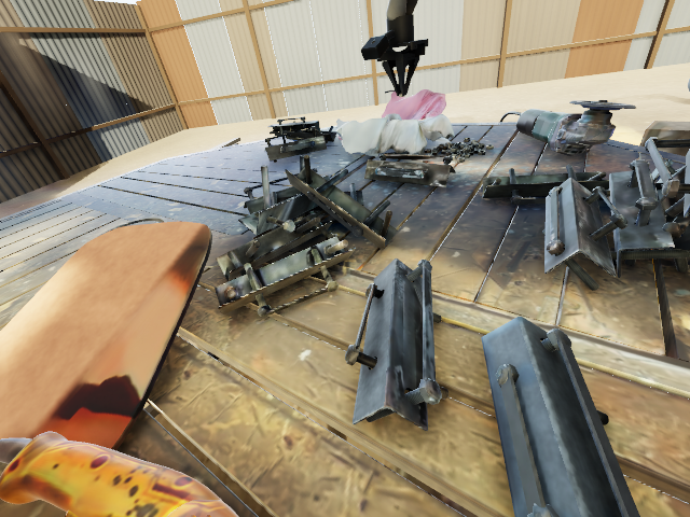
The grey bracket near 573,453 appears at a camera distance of 0.14 metres.
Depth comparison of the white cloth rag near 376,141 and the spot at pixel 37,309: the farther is the white cloth rag near 376,141.
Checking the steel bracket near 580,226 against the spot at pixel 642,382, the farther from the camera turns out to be the steel bracket near 580,226.
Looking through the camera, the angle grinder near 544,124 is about 0.57 metres away.
